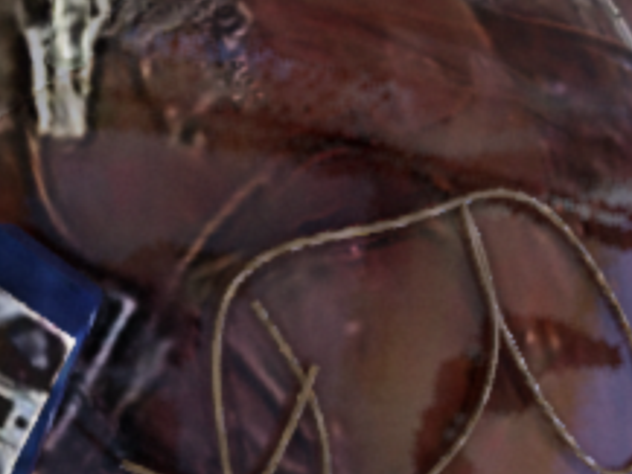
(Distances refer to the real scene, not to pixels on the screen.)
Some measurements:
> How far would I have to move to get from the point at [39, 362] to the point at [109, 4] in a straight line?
21.0 centimetres
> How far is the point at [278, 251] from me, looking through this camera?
34.2 centimetres
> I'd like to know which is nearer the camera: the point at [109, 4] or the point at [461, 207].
The point at [109, 4]
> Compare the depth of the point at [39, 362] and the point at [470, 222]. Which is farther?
The point at [470, 222]
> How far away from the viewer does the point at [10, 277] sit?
26.1 centimetres
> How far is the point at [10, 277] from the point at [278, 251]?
15.0 centimetres
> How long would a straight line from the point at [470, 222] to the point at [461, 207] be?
1.1 centimetres
